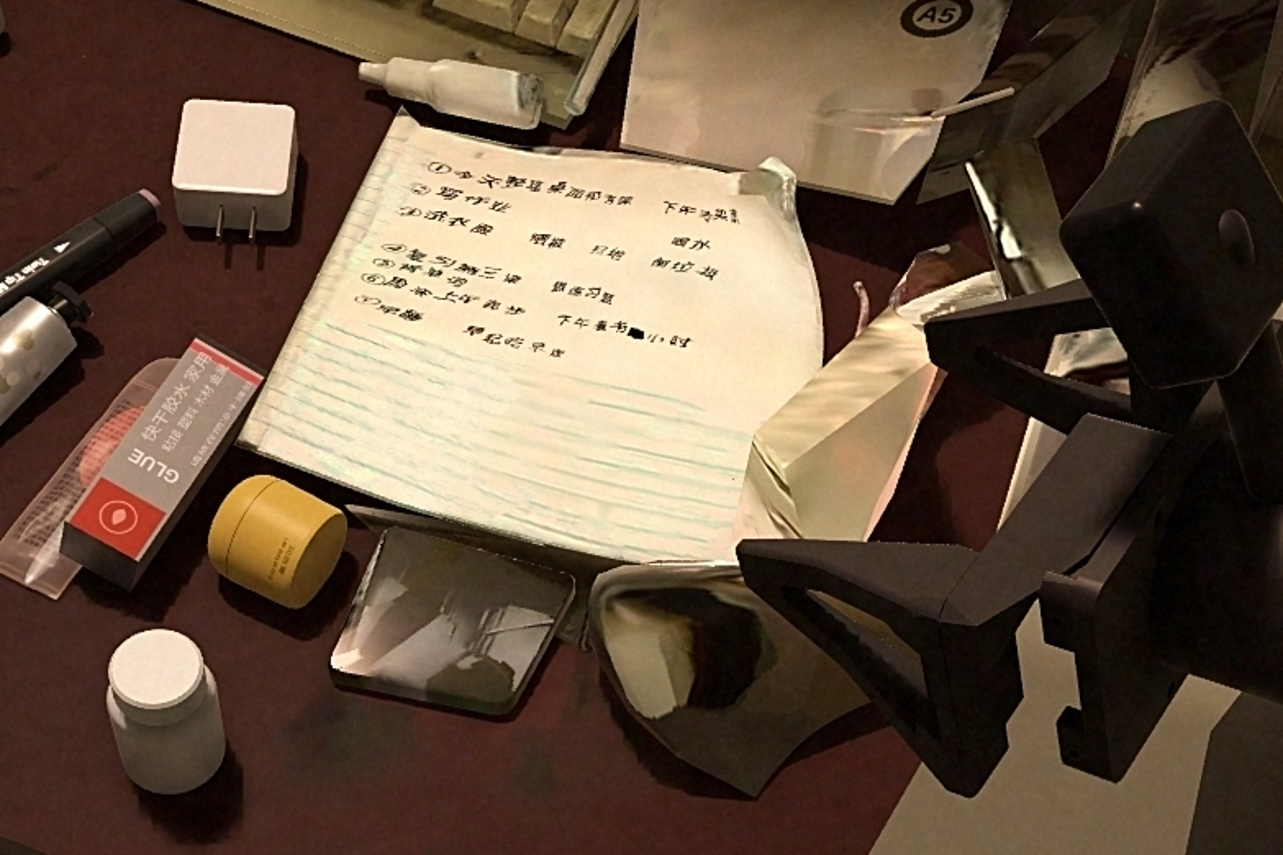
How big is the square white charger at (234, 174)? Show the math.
Actual span ≈ 5.3 cm
Endpoints: (230, 227), (240, 101)
Apparent span = sqrt((240 - 230)^2 + (227 - 101)^2) = 126 px
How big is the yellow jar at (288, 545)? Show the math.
Actual span ≈ 4.8 cm
Endpoints: (218, 510), (334, 568)
Apparent span = sqrt((334 - 218)^2 + (568 - 510)^2) = 130 px
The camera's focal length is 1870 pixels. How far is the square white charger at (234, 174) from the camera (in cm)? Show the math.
Depth = focal length * actual span / apparent span = 1870 * 5.3 / 126 = 78.7 cm
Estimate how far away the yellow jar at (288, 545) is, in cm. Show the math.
Depth = focal length * actual span / apparent span = 1870 * 4.8 / 130 = 69.0 cm
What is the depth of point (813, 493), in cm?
63.6
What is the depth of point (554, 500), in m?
0.703
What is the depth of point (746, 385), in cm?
73.6
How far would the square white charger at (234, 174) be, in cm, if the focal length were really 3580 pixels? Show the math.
Depth = focal length * actual span / apparent span = 3580 * 5.3 / 126 = 150.6 cm
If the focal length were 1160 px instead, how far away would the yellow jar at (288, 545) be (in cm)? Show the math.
Depth = focal length * actual span / apparent span = 1160 * 4.8 / 130 = 42.8 cm
